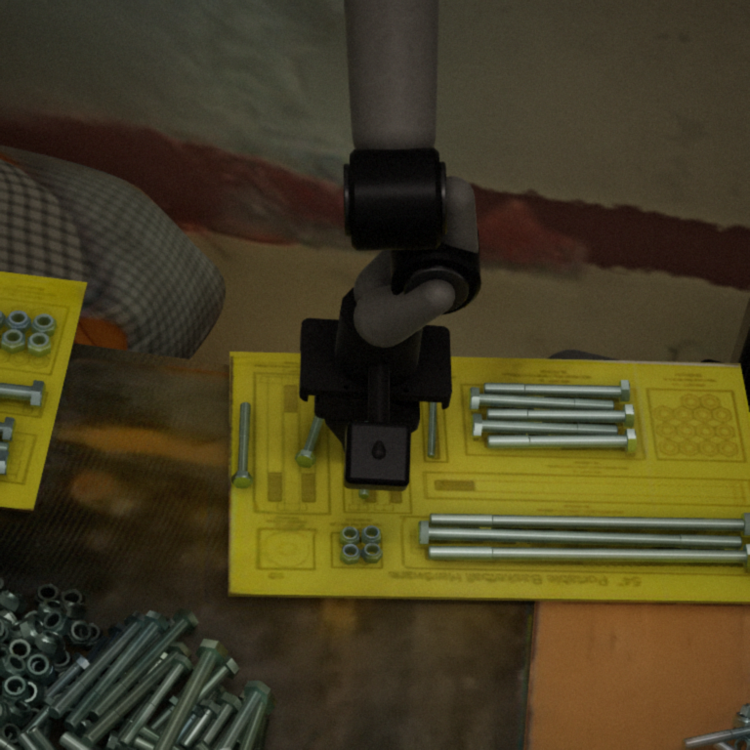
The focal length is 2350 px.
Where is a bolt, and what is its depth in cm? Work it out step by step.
Pixel: (602, 440)
Opposite edges: (487, 440), (636, 440)
Size in pixels = 636 - 487 = 149 px
Actual size ≈ 10.7 cm
Distance from the camera = focal length × actual size / size in pixels = 2350 × 10.7 / 149 = 168.8 cm
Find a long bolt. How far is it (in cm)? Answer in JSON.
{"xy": [659, 525], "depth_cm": 163.8}
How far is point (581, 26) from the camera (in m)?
3.155
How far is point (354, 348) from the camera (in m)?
1.552
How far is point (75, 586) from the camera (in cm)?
158.0
